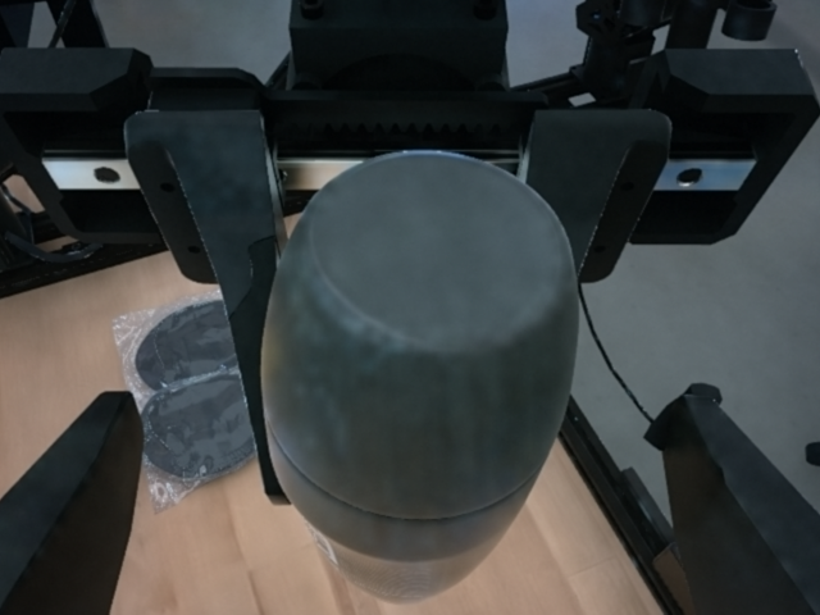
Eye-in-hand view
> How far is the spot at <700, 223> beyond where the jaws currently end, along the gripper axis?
Roughly 8.7 cm.
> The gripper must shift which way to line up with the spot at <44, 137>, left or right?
Going by the photo, left.
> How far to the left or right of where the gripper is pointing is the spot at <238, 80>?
Around 3.5 cm to the left.
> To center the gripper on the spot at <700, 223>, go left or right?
I'd say right.
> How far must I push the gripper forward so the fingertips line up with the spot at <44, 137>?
About 8.2 cm, forward only.
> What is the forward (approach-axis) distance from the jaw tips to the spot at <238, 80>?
Roughly 7.9 cm ahead of the tips.
